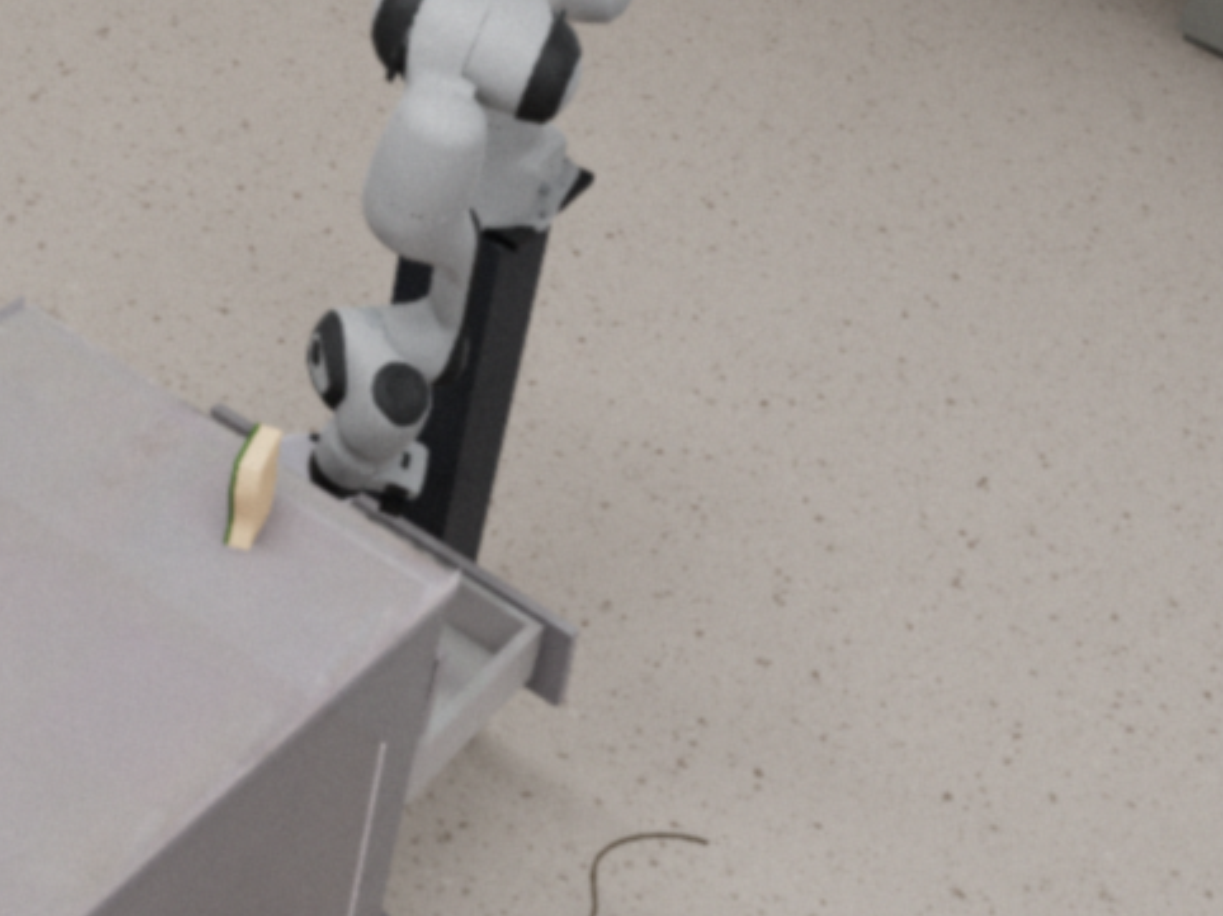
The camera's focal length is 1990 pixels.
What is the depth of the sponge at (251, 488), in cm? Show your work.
Actual size ≈ 12.9 cm
Edge pixels: (243, 547), (261, 424)
Apparent size = √((261 - 243)² + (547 - 424)²) = 124 px
Distance = focal length · actual size / apparent size = 1990 · 12.9 / 124 = 207.0 cm
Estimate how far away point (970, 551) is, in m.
3.579
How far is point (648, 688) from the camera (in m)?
3.196
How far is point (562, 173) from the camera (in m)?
2.592
